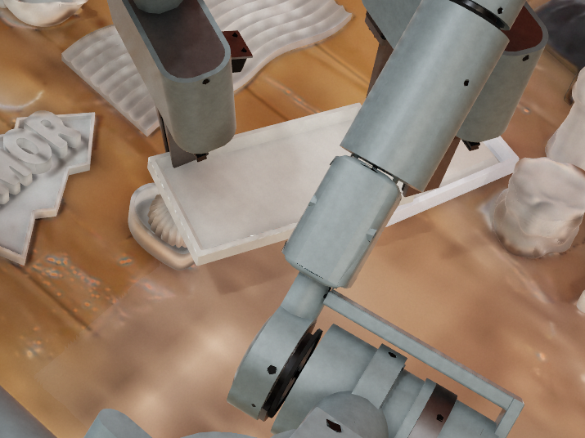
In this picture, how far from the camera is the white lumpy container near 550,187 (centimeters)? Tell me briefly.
Roughly 106.5 centimetres from the viewpoint.
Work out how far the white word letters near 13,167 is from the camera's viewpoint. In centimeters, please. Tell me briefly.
Around 103.8 centimetres.
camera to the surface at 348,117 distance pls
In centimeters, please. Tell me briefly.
Looks like 105.1 centimetres.
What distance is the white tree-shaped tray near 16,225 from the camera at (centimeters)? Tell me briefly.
I'd estimate 102.0 centimetres.
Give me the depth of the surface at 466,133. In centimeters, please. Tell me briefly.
Its depth is about 81.9 centimetres.
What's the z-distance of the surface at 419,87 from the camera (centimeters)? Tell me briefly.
About 67.4 centimetres.
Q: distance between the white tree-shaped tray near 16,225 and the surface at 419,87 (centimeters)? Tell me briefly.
Estimated: 45.6 centimetres.
